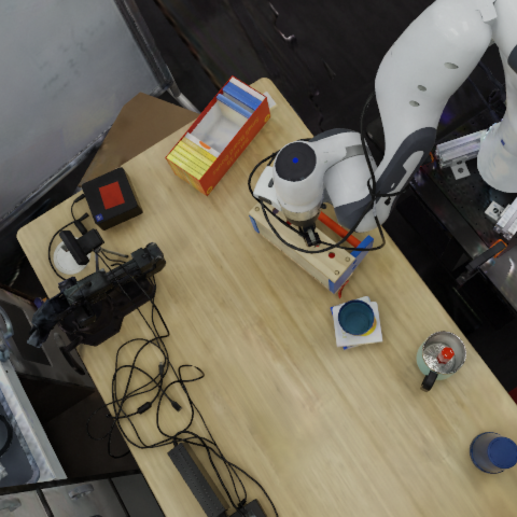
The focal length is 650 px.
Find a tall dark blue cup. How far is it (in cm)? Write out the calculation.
Pixel: (489, 451)
Opposite edges: (494, 432), (494, 473)
Size in the image = 473 - 432 = 41 px
Real size: about 8.1 cm
Distance from the camera = focal length * real size / size in the image = 650 * 8.1 / 41 = 128.4 cm
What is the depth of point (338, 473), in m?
1.392
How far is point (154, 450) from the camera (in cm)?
144.6
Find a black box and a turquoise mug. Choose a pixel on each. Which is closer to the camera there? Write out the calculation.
Black box: pixel (109, 200), depth: about 157.5 cm
Turquoise mug: pixel (434, 348), depth: about 143.0 cm
Compare the depths: 143.0 < 157.5
Closer to the camera: turquoise mug
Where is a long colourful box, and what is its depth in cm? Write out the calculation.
Pixel: (208, 128)
Opposite edges: (198, 117), (242, 152)
Size in the image = sqrt((242 - 198)^2 + (152 - 117)^2) = 56 px
Real size: about 13.7 cm
Distance from the camera = focal length * real size / size in the image = 650 * 13.7 / 56 = 159.0 cm
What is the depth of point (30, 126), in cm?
205.8
